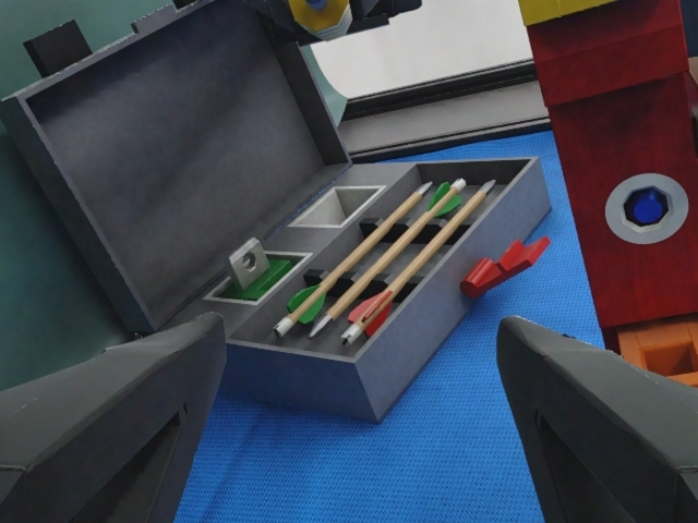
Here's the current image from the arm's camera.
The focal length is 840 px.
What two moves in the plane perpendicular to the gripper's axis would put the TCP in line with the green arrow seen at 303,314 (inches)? Left 1.6 in, down 7.8 in
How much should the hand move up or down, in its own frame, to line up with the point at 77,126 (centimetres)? Down 10.4 cm
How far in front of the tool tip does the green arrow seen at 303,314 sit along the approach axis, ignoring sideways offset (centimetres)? 30.0 cm
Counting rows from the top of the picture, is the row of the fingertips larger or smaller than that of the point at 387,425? Smaller
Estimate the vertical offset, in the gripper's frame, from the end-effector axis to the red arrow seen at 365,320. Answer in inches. Down 7.0 in
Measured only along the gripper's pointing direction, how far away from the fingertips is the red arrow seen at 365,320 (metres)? 0.266 m
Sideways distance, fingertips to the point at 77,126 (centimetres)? Left 19.0 cm
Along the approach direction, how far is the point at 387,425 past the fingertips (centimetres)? 21.8 cm
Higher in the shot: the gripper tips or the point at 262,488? The gripper tips
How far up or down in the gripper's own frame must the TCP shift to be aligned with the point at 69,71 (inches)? Down 2.5 in
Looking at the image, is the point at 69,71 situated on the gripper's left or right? Left
